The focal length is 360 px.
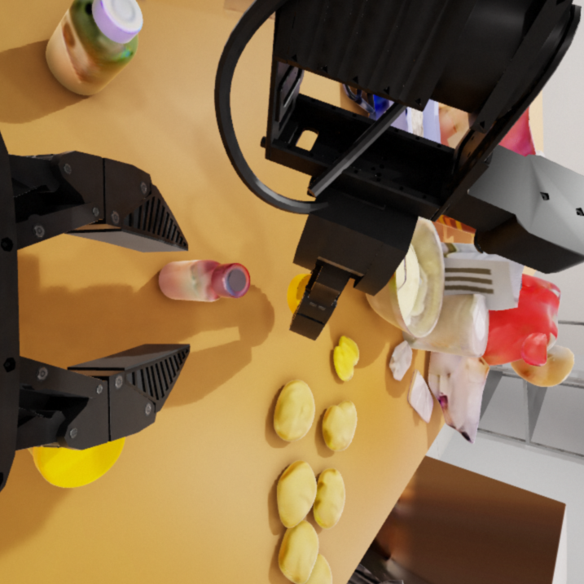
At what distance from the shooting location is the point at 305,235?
0.643 feet

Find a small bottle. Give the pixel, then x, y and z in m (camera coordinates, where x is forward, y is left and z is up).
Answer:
(78, 47), at (0.206, 0.123, 0.140)

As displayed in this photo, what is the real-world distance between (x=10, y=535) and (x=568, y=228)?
364 millimetres

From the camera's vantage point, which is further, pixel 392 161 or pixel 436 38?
pixel 392 161

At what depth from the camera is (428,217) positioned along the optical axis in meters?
0.19

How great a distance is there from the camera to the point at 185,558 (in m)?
0.32

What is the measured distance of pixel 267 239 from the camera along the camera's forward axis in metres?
0.38

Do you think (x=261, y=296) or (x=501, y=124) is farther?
(x=261, y=296)

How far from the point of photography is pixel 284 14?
0.13 metres

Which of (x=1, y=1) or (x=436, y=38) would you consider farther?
(x=1, y=1)

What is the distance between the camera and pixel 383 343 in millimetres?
578

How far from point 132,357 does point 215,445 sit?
21.0 centimetres

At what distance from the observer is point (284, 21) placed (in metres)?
0.13

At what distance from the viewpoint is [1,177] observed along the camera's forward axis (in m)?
0.07

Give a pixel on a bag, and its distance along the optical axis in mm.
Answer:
(470, 375), 697 mm

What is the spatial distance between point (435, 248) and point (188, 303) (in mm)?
415

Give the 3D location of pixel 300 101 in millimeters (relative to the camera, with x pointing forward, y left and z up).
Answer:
(198, -5, 104)

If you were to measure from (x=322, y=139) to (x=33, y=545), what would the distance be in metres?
0.32

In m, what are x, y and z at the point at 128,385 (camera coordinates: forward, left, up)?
(0.141, 0.065, -0.037)
